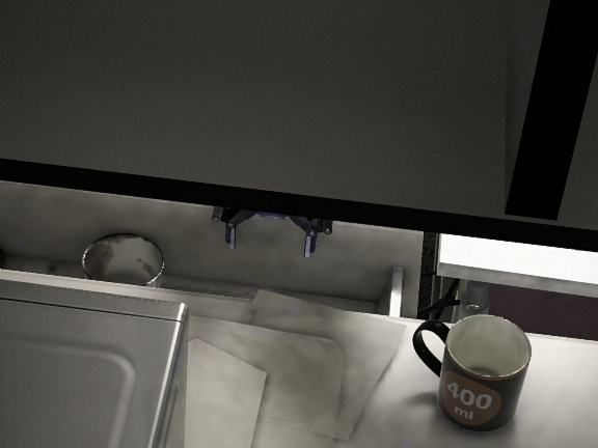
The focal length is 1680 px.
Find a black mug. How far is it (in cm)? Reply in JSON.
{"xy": [471, 386], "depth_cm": 173.2}
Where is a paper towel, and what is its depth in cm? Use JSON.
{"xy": [303, 361], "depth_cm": 181.7}
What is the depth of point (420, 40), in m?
1.136
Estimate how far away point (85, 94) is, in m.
1.054
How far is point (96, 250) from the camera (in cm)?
211.7
